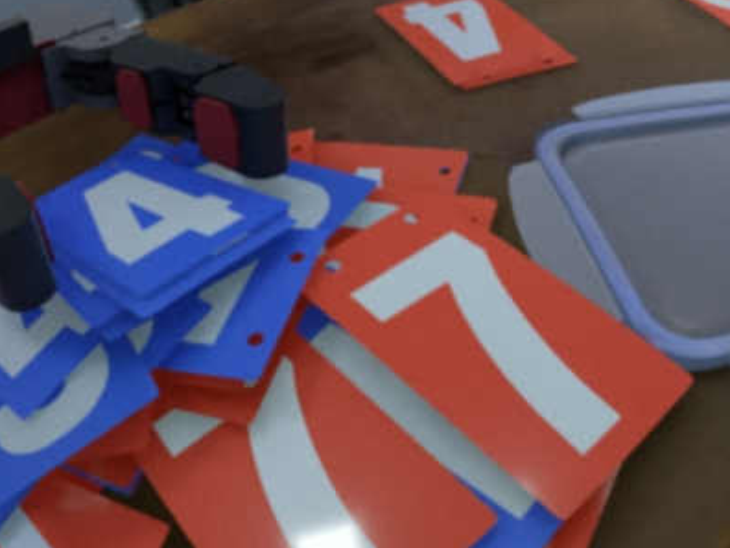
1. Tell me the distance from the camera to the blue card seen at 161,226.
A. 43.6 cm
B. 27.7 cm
B. 27.7 cm
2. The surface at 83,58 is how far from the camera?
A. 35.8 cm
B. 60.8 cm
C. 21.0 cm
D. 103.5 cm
A. 35.8 cm
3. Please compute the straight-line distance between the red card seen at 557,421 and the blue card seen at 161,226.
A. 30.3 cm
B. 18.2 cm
B. 18.2 cm
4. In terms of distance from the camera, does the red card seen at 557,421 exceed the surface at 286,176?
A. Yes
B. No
B. No
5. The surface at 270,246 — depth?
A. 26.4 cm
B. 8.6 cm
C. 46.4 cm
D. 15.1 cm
A. 26.4 cm
